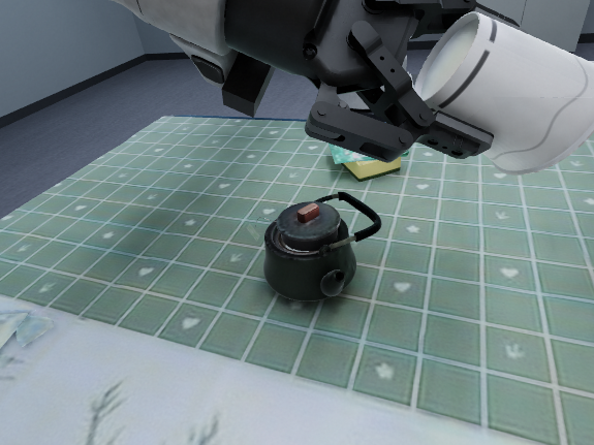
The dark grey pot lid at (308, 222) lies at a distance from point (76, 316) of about twenty-six centimetres.
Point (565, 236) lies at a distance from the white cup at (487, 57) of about thirty-one centimetres.
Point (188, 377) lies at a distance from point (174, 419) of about four centimetres.
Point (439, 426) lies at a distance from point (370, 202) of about twenty-nine centimetres.
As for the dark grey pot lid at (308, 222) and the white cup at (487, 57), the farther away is the dark grey pot lid.
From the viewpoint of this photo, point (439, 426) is twenty-eight centimetres away.
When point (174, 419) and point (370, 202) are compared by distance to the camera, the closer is point (174, 419).
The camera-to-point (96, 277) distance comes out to forty-five centimetres.
